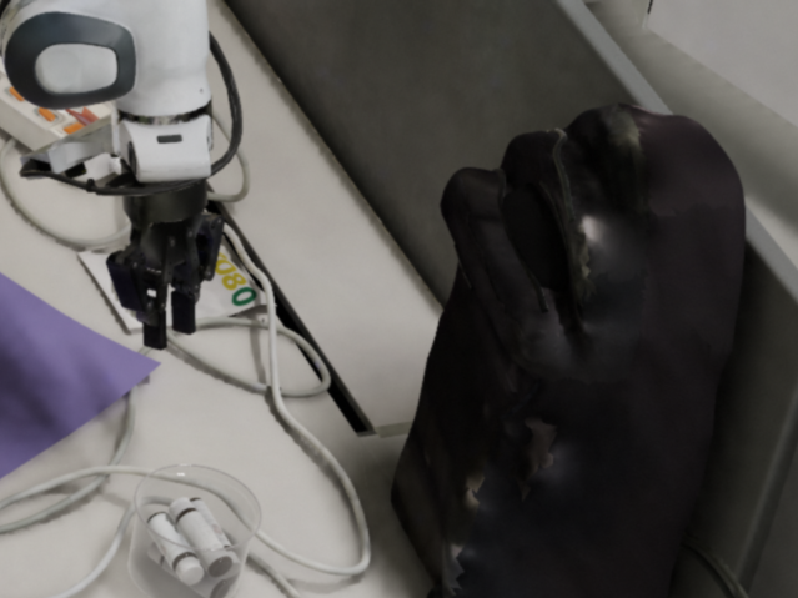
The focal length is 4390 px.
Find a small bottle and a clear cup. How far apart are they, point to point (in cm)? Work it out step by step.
Small bottle: pixel (189, 519), depth ≈ 380.7 cm
Clear cup: pixel (176, 571), depth ≈ 377.8 cm
Difference in the image plane ≈ 4.4 cm
Depth difference = 380.7 - 377.8 = 2.9 cm
Distance = sqrt(difference in the image plane^2 + depth difference^2) = sqrt(4.4^2 + 2.9^2) = 5.3 cm
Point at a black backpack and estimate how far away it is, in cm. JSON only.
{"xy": [607, 345], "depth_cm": 365.1}
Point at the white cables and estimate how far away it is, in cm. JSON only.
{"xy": [317, 443], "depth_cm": 399.5}
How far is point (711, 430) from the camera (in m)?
3.74
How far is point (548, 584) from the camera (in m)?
3.81
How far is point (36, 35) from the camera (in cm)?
369.4
